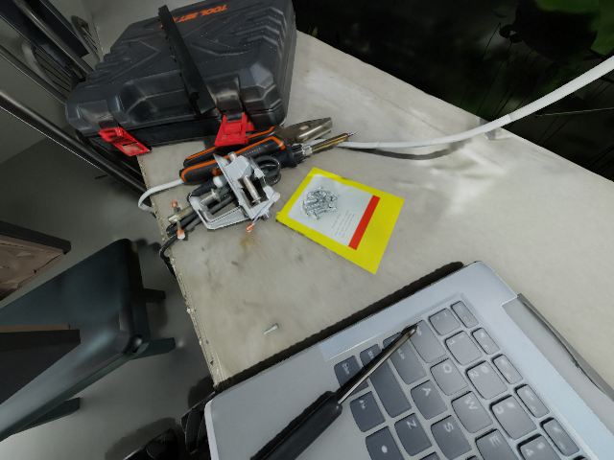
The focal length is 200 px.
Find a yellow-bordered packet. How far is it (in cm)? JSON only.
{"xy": [360, 230], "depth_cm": 19.1}
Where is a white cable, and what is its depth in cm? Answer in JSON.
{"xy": [575, 82], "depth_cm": 12.9}
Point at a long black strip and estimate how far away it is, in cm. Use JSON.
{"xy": [190, 76], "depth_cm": 21.9}
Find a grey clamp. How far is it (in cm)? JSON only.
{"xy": [262, 204], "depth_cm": 20.0}
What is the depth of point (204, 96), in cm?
20.0
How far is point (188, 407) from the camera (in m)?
0.625
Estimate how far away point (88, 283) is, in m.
0.503
